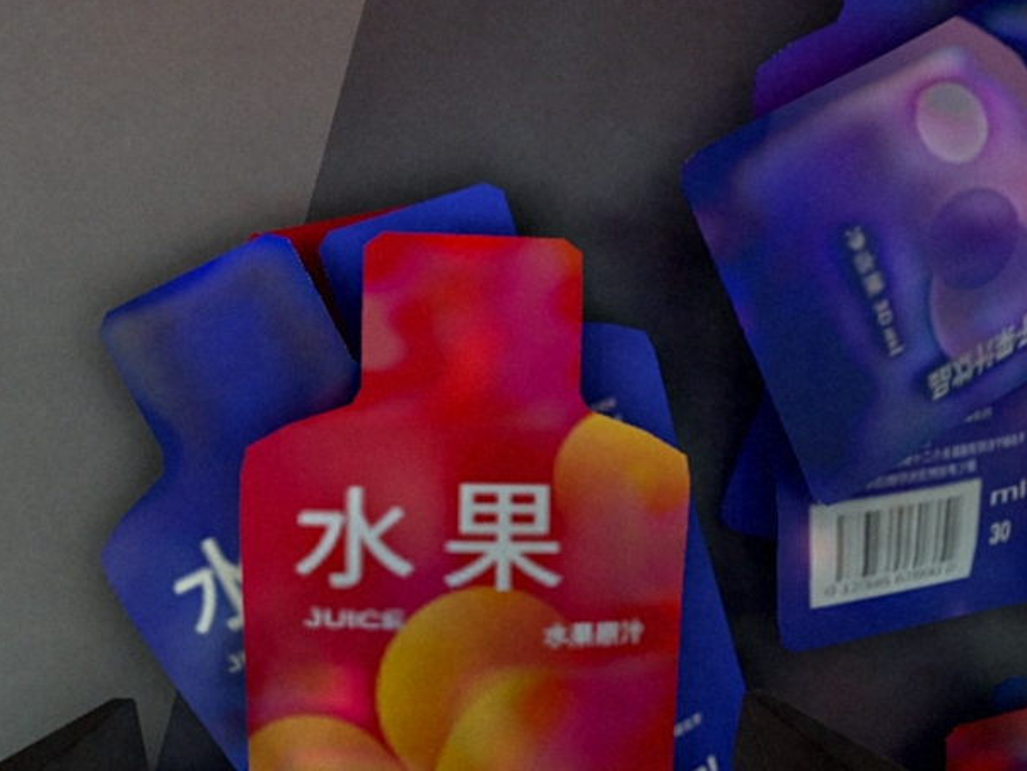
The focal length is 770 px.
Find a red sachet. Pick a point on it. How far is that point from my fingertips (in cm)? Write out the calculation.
Where the fingertips would meet: at (445, 728), depth ≈ 11.2 cm
Red sachet: at (379, 662), depth ≈ 11.1 cm
Ahead = object depth - fingertip depth = 11.1 - 11.2 = -0.1 cm
Right of the fingertips ≈ -0.9 cm
Down from the fingertips ≈ -1.0 cm
Distance = √(ahead² + right² + down²) = √((-0.1)² + (-0.9)² + (-1.0)²) = 1.3 cm
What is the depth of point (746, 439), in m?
0.150
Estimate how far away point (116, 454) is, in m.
0.128
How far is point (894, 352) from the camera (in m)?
0.131
